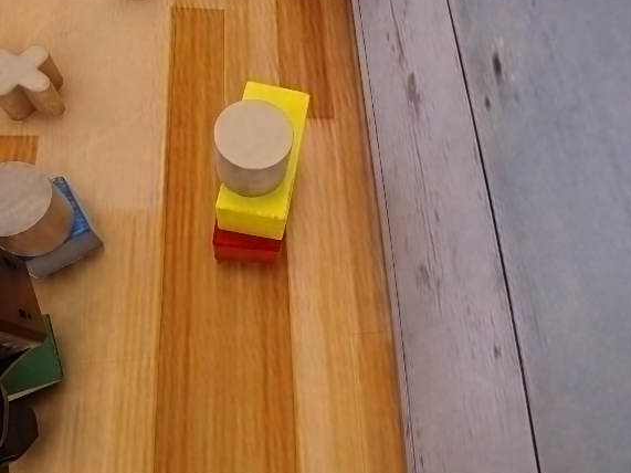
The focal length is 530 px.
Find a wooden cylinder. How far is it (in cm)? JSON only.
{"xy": [251, 124], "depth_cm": 19.0}
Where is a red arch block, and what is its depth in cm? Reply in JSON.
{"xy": [244, 245], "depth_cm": 23.0}
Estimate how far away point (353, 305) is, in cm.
25.8
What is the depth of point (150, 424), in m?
0.222
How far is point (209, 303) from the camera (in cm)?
24.6
